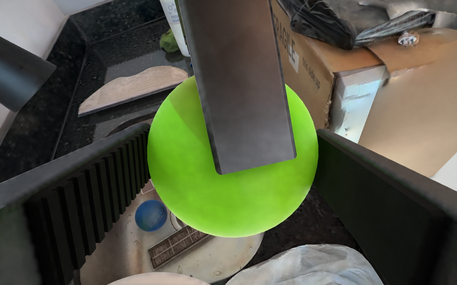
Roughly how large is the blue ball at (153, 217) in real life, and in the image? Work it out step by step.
Physical span ≈ 6.8 cm
Endpoints: (140, 204), (161, 226)
Span in the image = √((161 - 140)² + (226 - 204)²) = 30 px
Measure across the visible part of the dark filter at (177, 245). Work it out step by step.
Physical span ≈ 5.0 cm
Endpoints: (170, 234), (182, 253)
Span in the image = √((182 - 170)² + (253 - 234)²) = 22 px
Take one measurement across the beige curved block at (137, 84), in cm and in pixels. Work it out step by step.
Physical span ≈ 28.1 cm
Endpoints: (82, 102), (185, 70)
Span in the image = √((185 - 82)² + (102 - 70)²) = 108 px
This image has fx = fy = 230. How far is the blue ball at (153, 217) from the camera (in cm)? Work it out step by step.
Depth = focal length × physical span / span in the image = 230 × 6.8 / 30 = 52.1 cm
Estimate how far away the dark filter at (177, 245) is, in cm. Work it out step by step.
Depth = focal length × physical span / span in the image = 230 × 5.0 / 22 = 52.3 cm
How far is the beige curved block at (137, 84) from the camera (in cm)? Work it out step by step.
Depth = focal length × physical span / span in the image = 230 × 28.1 / 108 = 59.8 cm
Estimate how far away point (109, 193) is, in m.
0.06
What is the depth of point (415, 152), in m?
0.94
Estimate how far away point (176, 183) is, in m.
0.07
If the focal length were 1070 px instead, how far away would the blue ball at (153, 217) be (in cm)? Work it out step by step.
Depth = focal length × physical span / span in the image = 1070 × 6.8 / 30 = 242.5 cm
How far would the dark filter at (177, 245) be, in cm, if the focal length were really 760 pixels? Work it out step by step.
Depth = focal length × physical span / span in the image = 760 × 5.0 / 22 = 172.7 cm
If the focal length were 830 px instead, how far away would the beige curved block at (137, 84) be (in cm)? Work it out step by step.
Depth = focal length × physical span / span in the image = 830 × 28.1 / 108 = 216.0 cm
